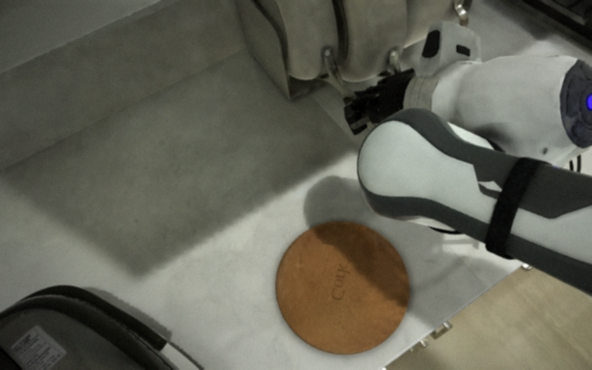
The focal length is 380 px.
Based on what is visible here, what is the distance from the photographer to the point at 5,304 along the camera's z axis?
0.575 meters

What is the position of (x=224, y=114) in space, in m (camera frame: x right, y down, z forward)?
(-0.135, -0.134, 0.720)

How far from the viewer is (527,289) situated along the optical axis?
1.389 m

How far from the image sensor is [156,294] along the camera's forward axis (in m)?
0.557

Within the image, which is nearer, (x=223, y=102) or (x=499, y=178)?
(x=499, y=178)

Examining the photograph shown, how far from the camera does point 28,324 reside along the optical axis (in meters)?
0.351

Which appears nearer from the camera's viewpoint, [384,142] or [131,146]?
[384,142]

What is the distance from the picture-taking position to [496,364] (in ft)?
4.202

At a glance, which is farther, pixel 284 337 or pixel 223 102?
pixel 223 102

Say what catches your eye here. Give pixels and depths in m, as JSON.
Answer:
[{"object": "round brown trivet", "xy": [351, 304], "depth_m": 0.511}, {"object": "pan rack", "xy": [260, 47], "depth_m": 0.716}]

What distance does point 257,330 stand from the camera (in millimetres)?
516

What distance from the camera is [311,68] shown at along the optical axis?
0.613 m

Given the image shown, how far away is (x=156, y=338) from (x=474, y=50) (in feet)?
1.553

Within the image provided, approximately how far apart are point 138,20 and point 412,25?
0.456 meters

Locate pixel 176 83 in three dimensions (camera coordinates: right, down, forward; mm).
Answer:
(-244, -208, 776)

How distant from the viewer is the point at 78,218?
2.092ft

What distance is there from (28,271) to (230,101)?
442 millimetres

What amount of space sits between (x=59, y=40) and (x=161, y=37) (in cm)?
68.1
